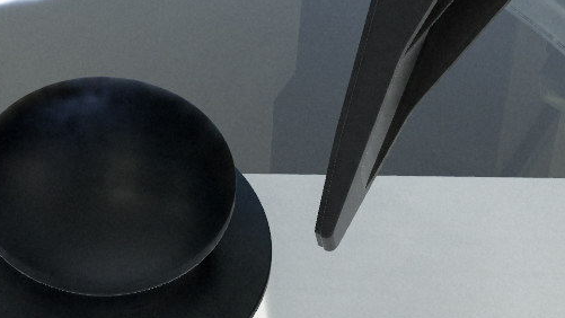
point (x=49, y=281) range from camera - 57.1 centimeters
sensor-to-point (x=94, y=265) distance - 56.8 centimeters
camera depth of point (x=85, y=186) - 57.1 centimeters
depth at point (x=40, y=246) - 56.9 centimeters
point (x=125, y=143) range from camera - 57.6 centimeters
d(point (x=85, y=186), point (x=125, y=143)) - 1.1 centimeters
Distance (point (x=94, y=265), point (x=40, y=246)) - 1.0 centimeters
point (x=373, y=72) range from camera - 55.8 centimeters
